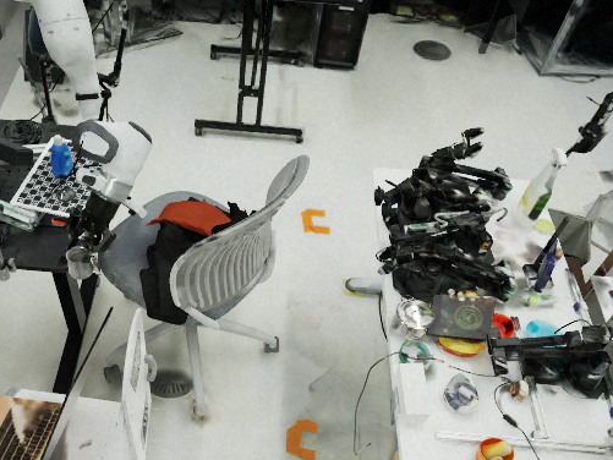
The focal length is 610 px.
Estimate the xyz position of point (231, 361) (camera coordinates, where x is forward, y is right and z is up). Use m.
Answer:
(2.339, -0.290, -0.511)

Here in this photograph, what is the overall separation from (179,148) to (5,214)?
5.251ft

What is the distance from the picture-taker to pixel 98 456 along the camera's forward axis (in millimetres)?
1183

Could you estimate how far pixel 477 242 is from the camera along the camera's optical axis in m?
1.914

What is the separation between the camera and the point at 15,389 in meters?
1.256

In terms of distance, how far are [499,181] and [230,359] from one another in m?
1.162

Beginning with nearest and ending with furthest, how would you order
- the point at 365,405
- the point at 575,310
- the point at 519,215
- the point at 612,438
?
the point at 612,438 < the point at 575,310 < the point at 519,215 < the point at 365,405

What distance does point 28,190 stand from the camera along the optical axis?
1.674m

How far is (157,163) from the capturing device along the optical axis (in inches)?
120.58

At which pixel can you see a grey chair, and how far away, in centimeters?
[222, 263], 171.5 centimeters

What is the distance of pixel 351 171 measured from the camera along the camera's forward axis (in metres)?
3.213

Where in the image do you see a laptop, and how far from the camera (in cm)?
(23,437), 117.8 cm

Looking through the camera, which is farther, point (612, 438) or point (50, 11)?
point (612, 438)

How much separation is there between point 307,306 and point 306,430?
0.559 meters

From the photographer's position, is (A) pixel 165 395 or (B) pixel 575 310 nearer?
(B) pixel 575 310

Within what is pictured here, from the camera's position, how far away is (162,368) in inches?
89.40

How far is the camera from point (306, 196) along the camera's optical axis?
3042 mm

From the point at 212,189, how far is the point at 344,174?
685 mm

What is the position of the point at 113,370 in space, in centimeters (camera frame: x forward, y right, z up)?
(217.0, -71.0, -51.4)
